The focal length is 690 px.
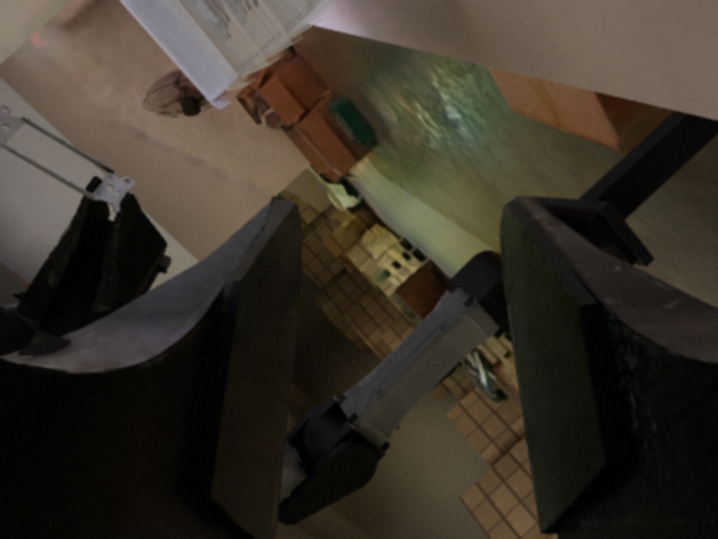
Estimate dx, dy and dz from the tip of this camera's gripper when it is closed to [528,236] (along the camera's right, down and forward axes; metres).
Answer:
(0.021, 0.010, -0.025)

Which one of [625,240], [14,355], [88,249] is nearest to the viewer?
[14,355]

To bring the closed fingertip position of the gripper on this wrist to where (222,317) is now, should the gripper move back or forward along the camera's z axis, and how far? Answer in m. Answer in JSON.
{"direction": "back", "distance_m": 0.047}

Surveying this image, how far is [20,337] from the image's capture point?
0.597 meters

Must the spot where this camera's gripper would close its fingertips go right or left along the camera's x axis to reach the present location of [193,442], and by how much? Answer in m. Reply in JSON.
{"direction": "left", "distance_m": 0.027}

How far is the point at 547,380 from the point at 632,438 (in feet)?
0.099

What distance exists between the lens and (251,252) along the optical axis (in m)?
0.107

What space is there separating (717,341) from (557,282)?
3.0 centimetres

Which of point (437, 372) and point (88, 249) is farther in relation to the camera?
point (437, 372)

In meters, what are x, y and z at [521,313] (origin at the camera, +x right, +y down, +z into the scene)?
(0.030, 0.008, 0.126)

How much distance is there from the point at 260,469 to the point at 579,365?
0.052m

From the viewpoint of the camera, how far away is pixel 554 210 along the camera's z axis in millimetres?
807

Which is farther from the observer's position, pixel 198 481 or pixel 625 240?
pixel 625 240

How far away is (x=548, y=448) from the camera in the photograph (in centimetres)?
10.9

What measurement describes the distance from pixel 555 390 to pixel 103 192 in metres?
0.456

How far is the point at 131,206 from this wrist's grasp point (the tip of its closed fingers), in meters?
0.405

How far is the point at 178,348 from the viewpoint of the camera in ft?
0.248

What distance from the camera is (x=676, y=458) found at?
0.065 meters

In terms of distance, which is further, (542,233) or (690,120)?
(690,120)

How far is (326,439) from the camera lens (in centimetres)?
76.6

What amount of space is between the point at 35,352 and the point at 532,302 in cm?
7.6

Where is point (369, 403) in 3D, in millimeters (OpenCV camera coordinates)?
(12, 149, 767)

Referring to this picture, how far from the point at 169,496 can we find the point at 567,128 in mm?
1362

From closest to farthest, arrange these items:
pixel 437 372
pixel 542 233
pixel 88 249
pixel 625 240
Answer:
pixel 542 233 < pixel 88 249 < pixel 625 240 < pixel 437 372

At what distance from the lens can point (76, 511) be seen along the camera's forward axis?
5.2cm

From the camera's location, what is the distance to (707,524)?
0.197 ft

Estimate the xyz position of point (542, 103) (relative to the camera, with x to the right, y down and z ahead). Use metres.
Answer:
(0.359, -0.325, 1.341)
